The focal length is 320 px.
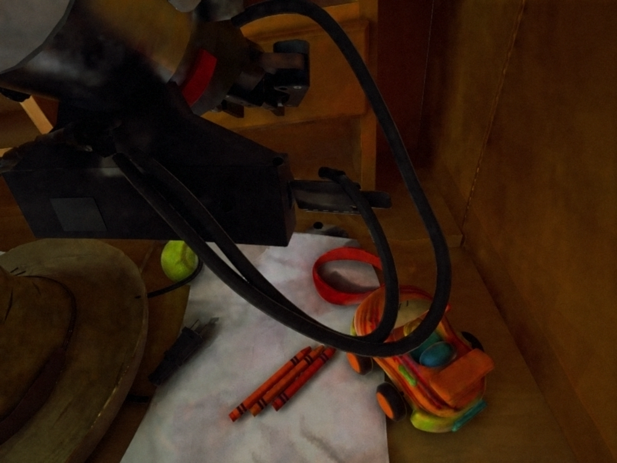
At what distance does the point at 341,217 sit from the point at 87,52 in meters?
0.37

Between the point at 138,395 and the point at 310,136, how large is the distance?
0.41 metres

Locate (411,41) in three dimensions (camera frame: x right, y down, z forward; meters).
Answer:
(0.137, -0.252, 0.426)

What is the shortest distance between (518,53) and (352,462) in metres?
0.34

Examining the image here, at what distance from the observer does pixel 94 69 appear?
0.10 meters

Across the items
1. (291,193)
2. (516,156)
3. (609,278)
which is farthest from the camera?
(516,156)

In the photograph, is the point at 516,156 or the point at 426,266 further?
the point at 426,266

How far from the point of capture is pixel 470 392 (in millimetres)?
231

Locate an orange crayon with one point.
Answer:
[279, 384]

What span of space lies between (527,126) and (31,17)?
291 mm

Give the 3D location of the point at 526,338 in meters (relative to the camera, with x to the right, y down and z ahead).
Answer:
(0.188, 0.092, 0.278)

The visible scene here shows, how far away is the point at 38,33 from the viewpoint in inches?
3.29

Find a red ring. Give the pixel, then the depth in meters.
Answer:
(345,252), 0.363 meters

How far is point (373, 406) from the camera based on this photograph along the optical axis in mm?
270

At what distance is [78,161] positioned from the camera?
0.14 metres

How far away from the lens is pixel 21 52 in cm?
8.6

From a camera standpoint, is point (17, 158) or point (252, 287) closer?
point (252, 287)

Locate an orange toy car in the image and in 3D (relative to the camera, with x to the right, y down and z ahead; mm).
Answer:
(458, 374), at (104, 99, 223)

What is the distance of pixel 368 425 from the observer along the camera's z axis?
0.26 m

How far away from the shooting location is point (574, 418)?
227 millimetres
